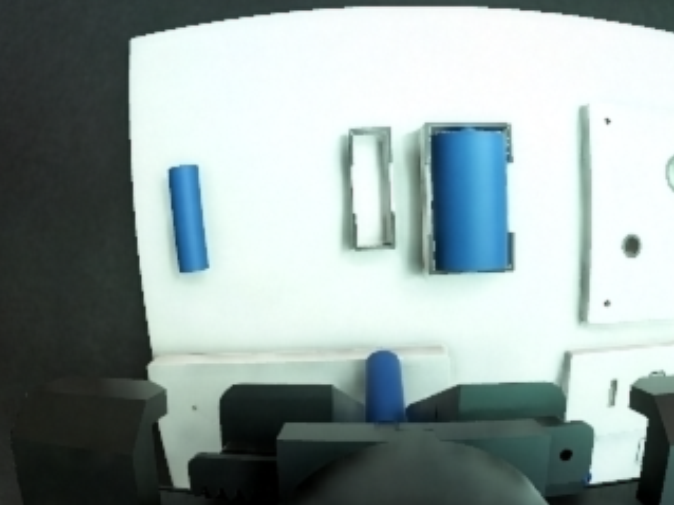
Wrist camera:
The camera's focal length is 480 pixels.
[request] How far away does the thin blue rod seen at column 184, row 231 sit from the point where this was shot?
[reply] 8.4 inches
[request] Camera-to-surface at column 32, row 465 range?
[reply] 3.3 inches
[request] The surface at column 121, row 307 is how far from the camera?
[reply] 9.6 inches
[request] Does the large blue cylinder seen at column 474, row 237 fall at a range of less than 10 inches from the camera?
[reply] Yep
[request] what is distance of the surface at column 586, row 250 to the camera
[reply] 8.4 inches
